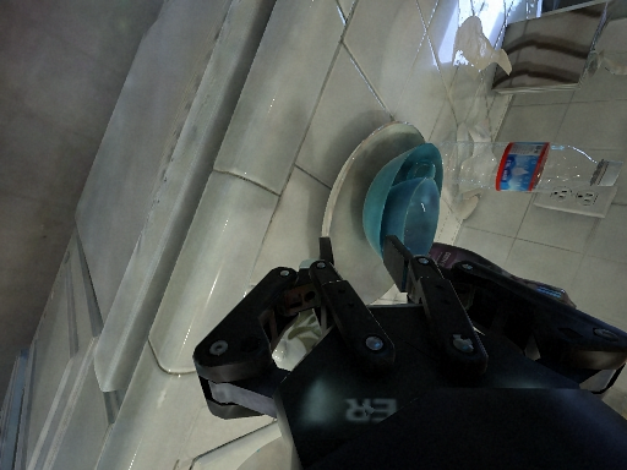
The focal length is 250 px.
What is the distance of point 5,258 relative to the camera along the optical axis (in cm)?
71.7

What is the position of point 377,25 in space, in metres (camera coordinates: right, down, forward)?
(0.061, -0.198, 0.231)

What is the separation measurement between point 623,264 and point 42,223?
4.736 ft

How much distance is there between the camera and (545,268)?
526mm

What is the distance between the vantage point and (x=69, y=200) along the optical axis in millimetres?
775

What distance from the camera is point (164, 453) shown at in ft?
0.648

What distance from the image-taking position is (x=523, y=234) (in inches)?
22.14

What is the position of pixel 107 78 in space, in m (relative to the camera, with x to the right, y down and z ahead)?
(-0.638, -0.483, 0.758)

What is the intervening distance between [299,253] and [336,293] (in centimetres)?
15.2

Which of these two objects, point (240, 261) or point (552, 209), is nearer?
point (240, 261)

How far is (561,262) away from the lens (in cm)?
51.3

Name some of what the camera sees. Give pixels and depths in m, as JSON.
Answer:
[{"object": "blue bowl", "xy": [403, 167], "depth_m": 0.304}, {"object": "clear water bottle", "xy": [555, 160], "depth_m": 0.285}]

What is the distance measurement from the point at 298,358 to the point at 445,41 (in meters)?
0.424

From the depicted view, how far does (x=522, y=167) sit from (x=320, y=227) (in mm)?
269

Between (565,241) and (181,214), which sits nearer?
(181,214)

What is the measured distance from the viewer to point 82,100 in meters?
0.735

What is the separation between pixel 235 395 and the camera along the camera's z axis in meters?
0.077

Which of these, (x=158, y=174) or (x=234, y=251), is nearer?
(x=234, y=251)
